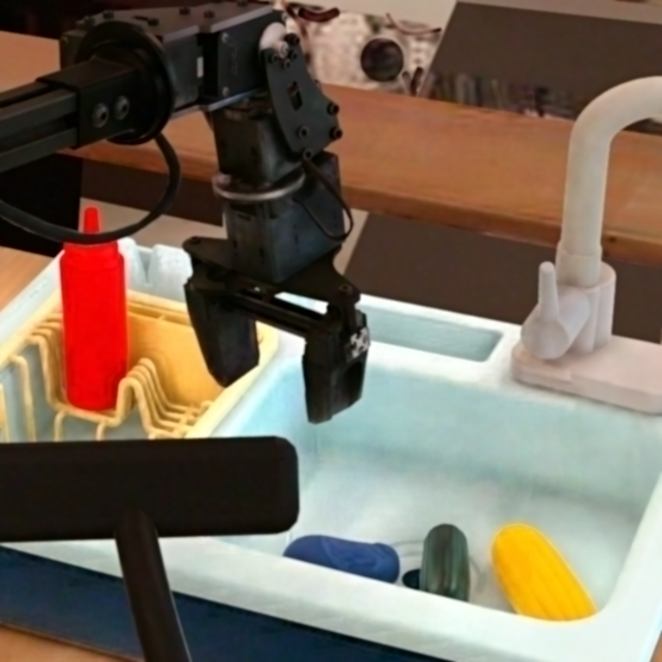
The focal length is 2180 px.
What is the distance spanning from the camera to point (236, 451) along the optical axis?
609 mm

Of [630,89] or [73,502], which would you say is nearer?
[73,502]

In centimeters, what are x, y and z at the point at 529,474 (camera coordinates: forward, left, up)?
(113.6, -10.4, -7.5)

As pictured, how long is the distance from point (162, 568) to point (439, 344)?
0.61 meters

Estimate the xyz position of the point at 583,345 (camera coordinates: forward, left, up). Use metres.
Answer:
(1.123, -0.130, -0.007)

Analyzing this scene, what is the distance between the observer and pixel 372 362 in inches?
45.06

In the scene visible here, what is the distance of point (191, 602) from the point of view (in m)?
1.02

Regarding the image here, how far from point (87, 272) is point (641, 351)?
28.9cm

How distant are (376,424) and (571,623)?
22.6 centimetres

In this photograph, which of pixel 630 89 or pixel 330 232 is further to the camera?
pixel 630 89

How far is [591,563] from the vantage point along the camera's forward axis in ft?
3.56

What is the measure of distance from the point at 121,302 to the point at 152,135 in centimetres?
28.5

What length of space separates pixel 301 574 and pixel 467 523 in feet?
0.51

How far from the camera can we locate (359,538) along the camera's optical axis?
1097 millimetres

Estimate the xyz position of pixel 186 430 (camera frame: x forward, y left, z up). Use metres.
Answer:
(1.068, 0.071, -0.049)

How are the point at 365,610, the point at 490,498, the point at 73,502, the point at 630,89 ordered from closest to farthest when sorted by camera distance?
the point at 73,502 < the point at 365,610 < the point at 630,89 < the point at 490,498

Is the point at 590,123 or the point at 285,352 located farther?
the point at 285,352

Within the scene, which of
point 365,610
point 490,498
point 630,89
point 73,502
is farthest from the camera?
point 490,498

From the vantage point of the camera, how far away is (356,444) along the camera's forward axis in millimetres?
1158

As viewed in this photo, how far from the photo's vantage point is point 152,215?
2.881 ft

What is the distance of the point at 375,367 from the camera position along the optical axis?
1144 millimetres

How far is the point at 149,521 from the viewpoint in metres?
0.60

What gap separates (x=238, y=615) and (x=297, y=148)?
0.23 meters
